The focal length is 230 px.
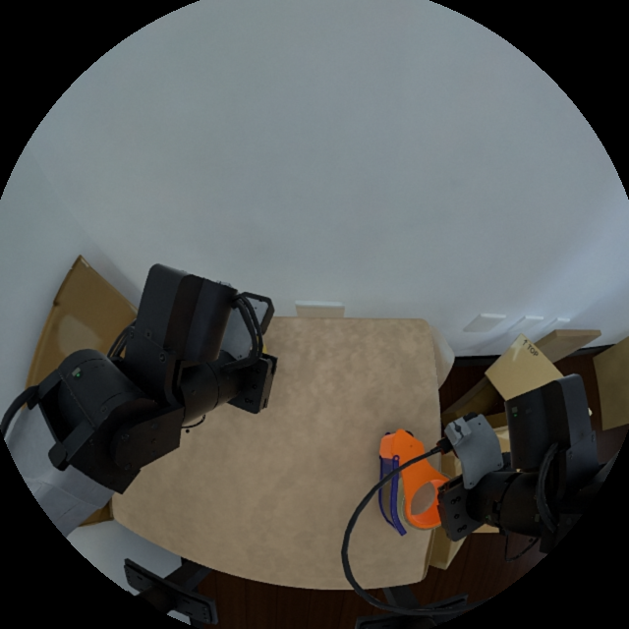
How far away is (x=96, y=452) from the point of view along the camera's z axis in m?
0.061

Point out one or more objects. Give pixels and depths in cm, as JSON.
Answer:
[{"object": "white wall plate", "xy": [480, 323], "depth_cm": 46.2}]

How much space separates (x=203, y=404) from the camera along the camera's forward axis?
0.162 meters

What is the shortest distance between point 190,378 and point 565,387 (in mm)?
270

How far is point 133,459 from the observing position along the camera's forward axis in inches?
3.13

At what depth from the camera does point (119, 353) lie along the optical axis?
13.7cm

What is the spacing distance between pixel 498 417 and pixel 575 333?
1.380 ft

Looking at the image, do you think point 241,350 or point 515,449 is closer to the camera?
point 515,449

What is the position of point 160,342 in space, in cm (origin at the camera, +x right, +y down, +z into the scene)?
(-9.5, 1.7, 12.0)

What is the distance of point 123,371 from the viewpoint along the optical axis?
0.420 ft

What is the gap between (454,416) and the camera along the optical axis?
59.3cm

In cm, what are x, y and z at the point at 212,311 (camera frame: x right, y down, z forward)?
(-7.0, -0.2, 14.8)

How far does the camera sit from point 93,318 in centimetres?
29.1

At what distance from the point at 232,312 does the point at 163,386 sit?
0.446 ft

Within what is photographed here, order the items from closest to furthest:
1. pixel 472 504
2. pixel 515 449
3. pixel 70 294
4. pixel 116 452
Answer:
1. pixel 116 452
2. pixel 515 449
3. pixel 472 504
4. pixel 70 294

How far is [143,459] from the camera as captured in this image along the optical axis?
0.288ft

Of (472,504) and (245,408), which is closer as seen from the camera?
(472,504)

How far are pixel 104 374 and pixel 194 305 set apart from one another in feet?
0.245
